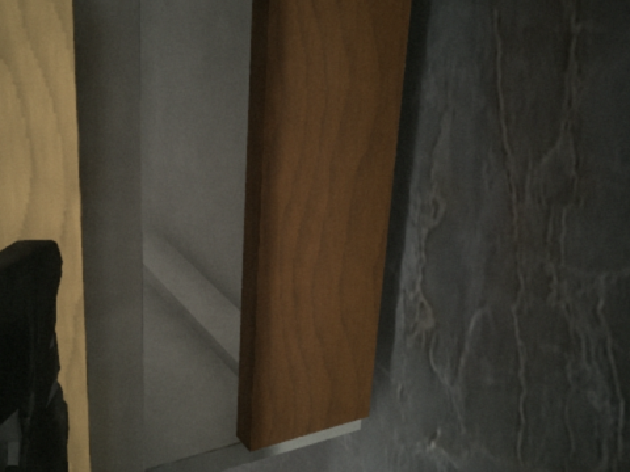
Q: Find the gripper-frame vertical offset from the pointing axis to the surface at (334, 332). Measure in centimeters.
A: down: 5.7 cm
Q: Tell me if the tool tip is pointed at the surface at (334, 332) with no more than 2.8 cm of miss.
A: nope
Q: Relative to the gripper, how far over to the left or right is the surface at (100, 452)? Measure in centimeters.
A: left: 3.0 cm
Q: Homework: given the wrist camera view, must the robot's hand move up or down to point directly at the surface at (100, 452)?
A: down
